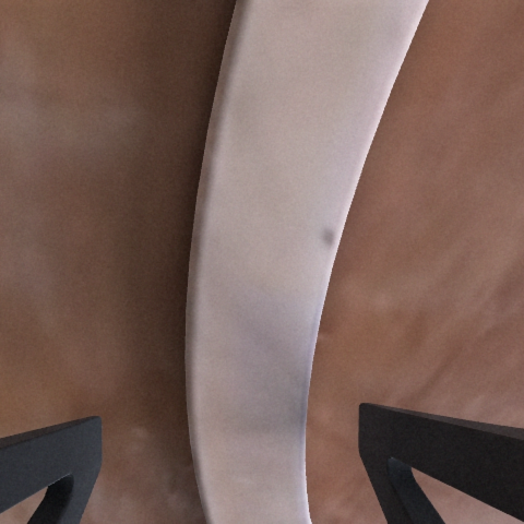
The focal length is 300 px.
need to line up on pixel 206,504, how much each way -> Adjust 0.8 cm to the left and 2.9 cm down.
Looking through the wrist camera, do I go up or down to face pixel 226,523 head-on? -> Needs to go down.
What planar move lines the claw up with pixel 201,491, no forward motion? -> It needs 0.9 cm to the left and 2.3 cm down.
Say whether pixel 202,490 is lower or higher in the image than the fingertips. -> In the image, pixel 202,490 appears lower than the fingertips.
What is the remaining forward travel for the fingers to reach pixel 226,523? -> 1.2 cm.
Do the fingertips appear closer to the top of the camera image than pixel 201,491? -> Yes.
